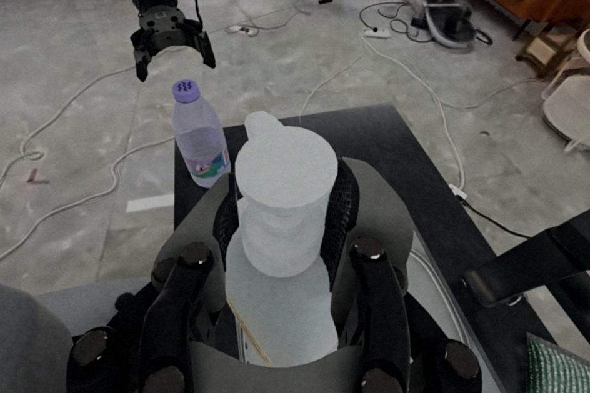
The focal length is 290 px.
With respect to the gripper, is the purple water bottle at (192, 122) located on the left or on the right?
left

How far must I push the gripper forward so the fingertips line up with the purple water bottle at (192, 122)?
23.0 centimeters

